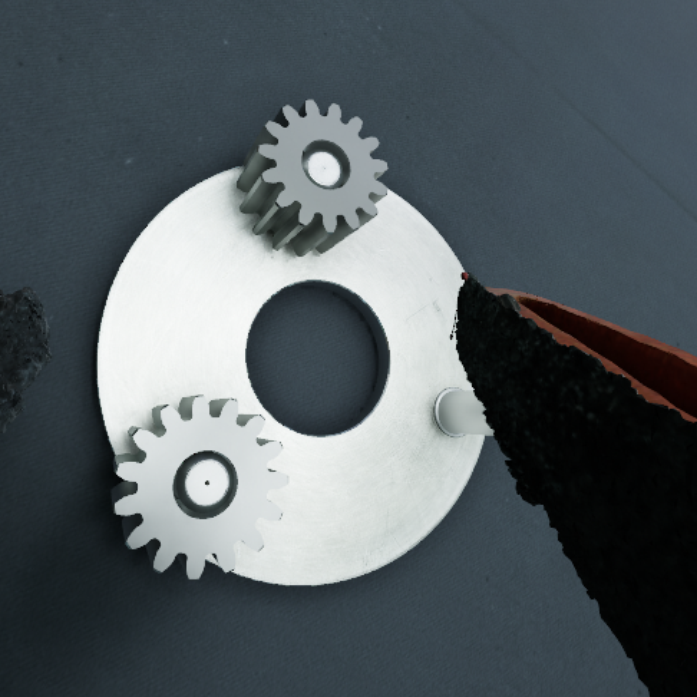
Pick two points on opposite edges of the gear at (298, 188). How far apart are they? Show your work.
Physical span ~ 4.4 cm
Endpoints: (252, 231), (358, 134)
Span in pixels = sqrt((358 - 252)**2 + (231 - 134)**2) = 144 px
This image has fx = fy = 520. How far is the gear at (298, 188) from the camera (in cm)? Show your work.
Depth = focal length * physical span / span in pixels = 520 * 4.4 / 144 = 15.9 cm
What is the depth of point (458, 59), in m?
0.23
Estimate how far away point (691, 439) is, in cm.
3.3
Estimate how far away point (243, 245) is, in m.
0.17
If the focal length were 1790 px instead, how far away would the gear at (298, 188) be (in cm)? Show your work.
Depth = focal length * physical span / span in pixels = 1790 * 4.4 / 144 = 54.7 cm
